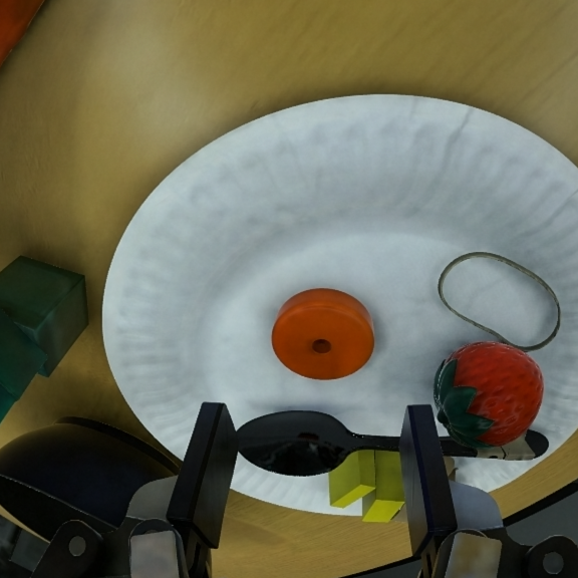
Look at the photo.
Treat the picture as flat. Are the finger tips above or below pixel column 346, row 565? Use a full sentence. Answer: In the picture, the finger tips are above pixel column 346, row 565.
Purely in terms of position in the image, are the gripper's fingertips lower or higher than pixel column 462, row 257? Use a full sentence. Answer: The gripper's fingertips are lower in the image.
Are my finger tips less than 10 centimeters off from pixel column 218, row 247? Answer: Yes.
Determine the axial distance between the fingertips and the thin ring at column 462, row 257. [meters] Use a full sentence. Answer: Moving straight along its axis, the tool tip reaches the level of the thin ring at column 462, row 257 after 0.04 meters.
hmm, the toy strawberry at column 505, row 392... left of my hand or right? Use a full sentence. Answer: Relative to my fingers, the toy strawberry at column 505, row 392 is on my right.
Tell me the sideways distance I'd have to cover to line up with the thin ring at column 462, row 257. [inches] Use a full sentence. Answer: The lateral move that lines the hand up with the thin ring at column 462, row 257 is 2 inches to the right.
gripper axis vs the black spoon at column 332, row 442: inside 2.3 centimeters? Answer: No.
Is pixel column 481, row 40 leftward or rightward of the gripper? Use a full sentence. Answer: Relative to my fingers, pixel column 481, row 40 is on my right.
